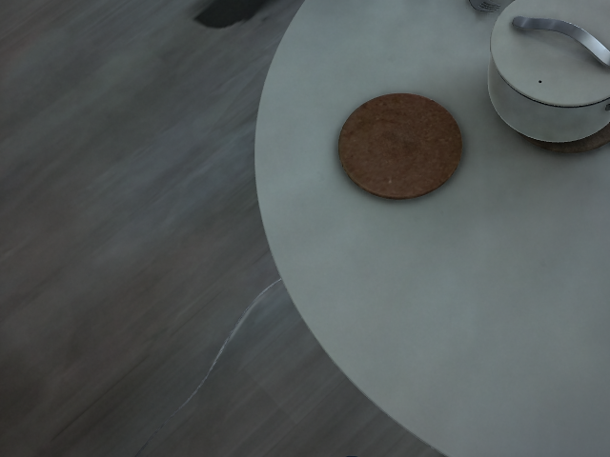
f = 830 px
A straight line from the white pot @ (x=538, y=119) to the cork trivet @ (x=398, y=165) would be 8 inches long.
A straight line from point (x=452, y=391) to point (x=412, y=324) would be 4 inches long.
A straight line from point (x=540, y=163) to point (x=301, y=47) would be 17 inches long.
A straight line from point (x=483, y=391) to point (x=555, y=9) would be 21 inches long.
